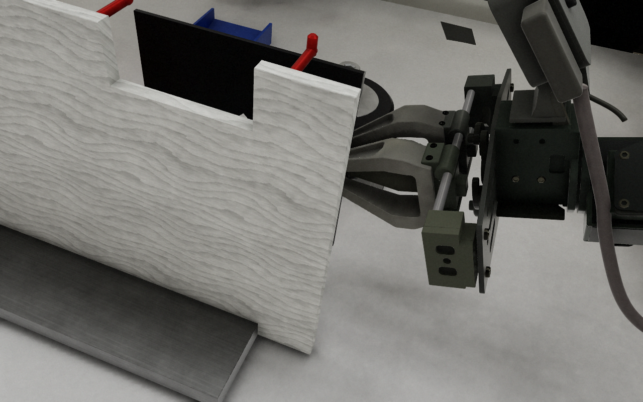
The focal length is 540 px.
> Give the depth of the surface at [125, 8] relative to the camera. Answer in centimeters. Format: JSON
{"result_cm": 67.7}
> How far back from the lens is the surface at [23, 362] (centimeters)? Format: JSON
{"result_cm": 33.6}
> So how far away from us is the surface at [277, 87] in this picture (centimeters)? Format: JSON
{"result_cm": 22.7}
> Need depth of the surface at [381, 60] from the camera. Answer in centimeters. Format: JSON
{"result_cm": 65.3}
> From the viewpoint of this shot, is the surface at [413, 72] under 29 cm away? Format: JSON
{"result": false}
